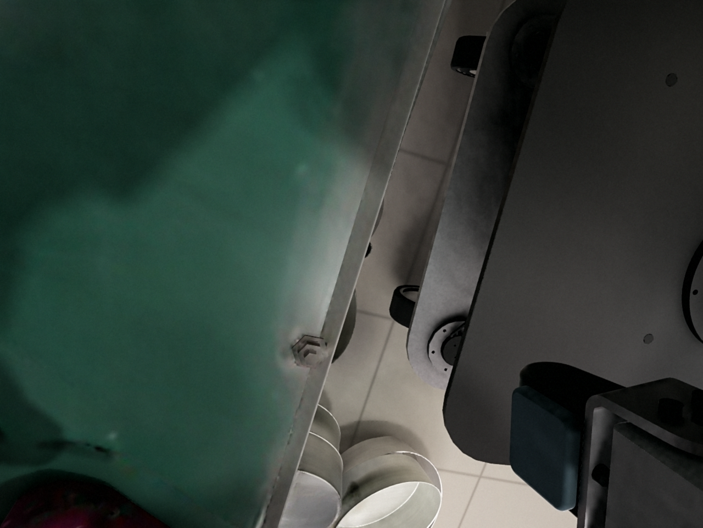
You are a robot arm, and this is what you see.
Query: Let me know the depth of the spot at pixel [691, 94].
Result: 54.1 cm.
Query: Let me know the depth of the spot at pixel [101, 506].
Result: 17.4 cm.
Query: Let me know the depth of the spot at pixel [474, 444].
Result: 62.7 cm.
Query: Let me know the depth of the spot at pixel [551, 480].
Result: 10.9 cm.
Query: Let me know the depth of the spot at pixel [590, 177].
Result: 55.1 cm.
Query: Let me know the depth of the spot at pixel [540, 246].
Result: 56.5 cm.
